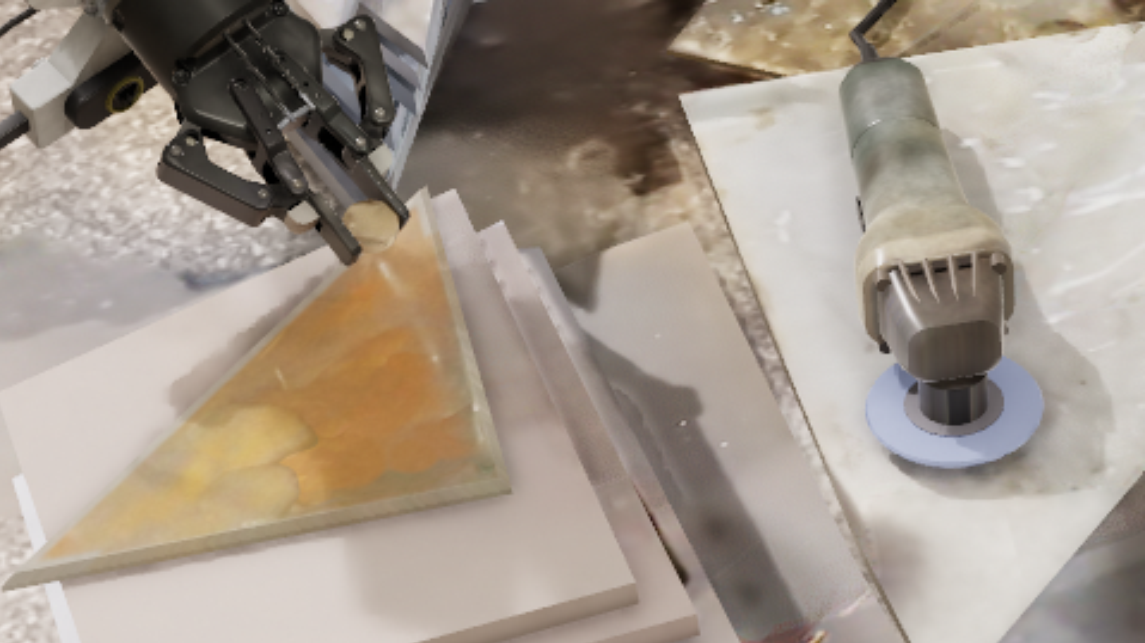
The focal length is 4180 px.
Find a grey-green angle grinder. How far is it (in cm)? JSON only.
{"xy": [928, 259], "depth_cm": 223.9}
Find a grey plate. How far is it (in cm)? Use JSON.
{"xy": [299, 625], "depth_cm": 208.3}
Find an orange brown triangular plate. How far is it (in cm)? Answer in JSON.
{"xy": [319, 407], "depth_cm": 215.7}
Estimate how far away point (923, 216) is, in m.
2.265
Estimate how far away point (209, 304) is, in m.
2.227
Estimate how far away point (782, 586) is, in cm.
219.3
